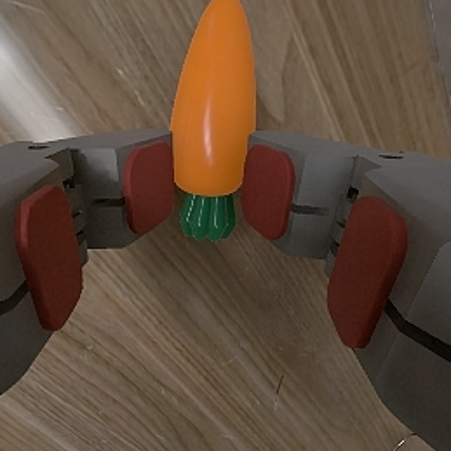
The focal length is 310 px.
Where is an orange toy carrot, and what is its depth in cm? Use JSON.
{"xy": [216, 134], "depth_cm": 11.6}
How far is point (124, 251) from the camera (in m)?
0.191
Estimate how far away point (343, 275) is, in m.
0.071
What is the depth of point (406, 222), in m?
0.053
